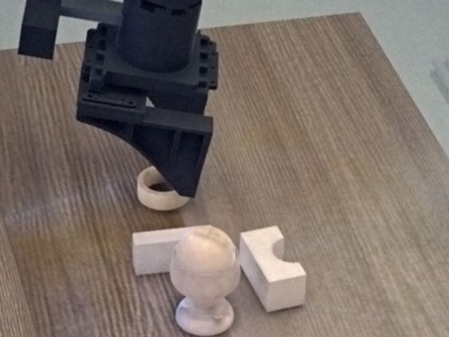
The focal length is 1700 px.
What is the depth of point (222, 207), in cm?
134.3
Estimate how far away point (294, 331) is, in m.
1.23
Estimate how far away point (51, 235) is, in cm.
130.8
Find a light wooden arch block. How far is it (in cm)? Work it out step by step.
Position in the image: (254, 247)
Edges: (251, 230), (294, 306)
Span in pixels = √((294 - 251)² + (306 - 230)²) = 87 px
Actual span ≈ 6.8 cm
Distance from the camera = focal length × actual span / span in pixels = 1700 × 6.8 / 87 = 132.9 cm
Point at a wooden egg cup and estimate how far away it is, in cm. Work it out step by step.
Position in the image: (197, 304)
Edges: (177, 289), (233, 290)
Span in pixels = √((233 - 177)² + (290 - 289)²) = 56 px
Actual span ≈ 4.0 cm
Distance from the camera = focal length × actual span / span in pixels = 1700 × 4.0 / 56 = 121.4 cm
